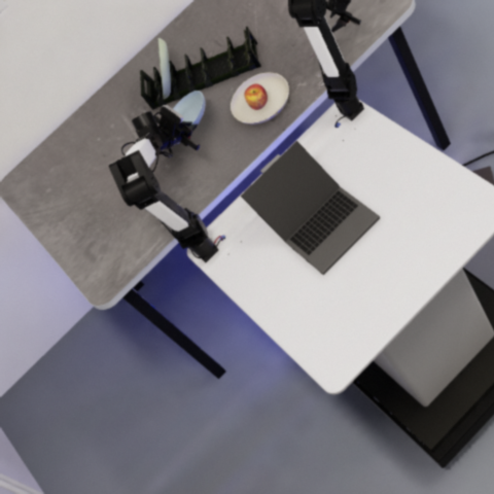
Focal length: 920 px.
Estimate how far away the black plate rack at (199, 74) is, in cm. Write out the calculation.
True size: about 40.5 cm
Edge pixels: (141, 93), (256, 45)
Size in the image = sqrt((256 - 141)^2 + (93 - 45)^2) = 125 px
Depth = focal length * true size / size in the image = 920 * 40.5 / 125 = 298.1 cm
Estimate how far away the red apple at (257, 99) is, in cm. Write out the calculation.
True size: about 7.7 cm
Edge pixels: (250, 85), (262, 108)
Size in the image = sqrt((262 - 250)^2 + (108 - 85)^2) = 26 px
Depth = focal length * true size / size in the image = 920 * 7.7 / 26 = 272.5 cm
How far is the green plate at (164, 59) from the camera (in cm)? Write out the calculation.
True size: about 18.4 cm
Edge pixels: (162, 39), (167, 97)
Size in the image = sqrt((167 - 162)^2 + (97 - 39)^2) = 58 px
Depth = focal length * true size / size in the image = 920 * 18.4 / 58 = 291.9 cm
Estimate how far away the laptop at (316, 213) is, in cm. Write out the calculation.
True size: about 32.2 cm
Edge pixels: (268, 168), (351, 247)
Size in the image = sqrt((351 - 268)^2 + (247 - 168)^2) = 115 px
Depth = focal length * true size / size in the image = 920 * 32.2 / 115 = 257.6 cm
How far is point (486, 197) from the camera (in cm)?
239.5
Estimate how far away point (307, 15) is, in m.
2.44
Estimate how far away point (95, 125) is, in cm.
311.9
